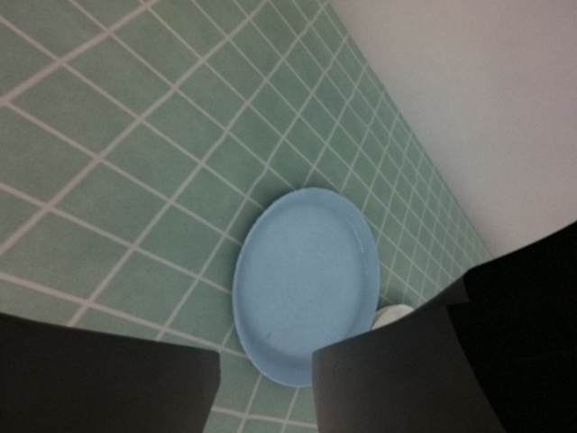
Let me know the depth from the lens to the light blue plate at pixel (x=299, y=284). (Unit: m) Close to 0.201m.
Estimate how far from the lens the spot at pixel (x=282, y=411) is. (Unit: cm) Somewhere near 18.5cm.
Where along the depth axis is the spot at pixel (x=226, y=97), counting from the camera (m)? Somewhere near 0.181m.
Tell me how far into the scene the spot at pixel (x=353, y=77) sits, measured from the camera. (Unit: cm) The spot at pixel (x=353, y=77) sits about 28.6cm away.
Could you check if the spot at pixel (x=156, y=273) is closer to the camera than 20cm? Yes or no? yes
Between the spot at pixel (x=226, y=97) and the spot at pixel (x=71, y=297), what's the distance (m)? Best guess: 0.181m.
